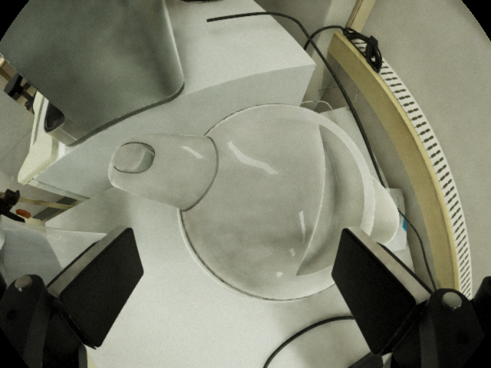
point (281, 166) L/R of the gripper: right
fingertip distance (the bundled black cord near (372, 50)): 0.337 meters
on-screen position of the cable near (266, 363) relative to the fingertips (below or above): below
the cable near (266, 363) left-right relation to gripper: right
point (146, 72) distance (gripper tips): 0.177 meters
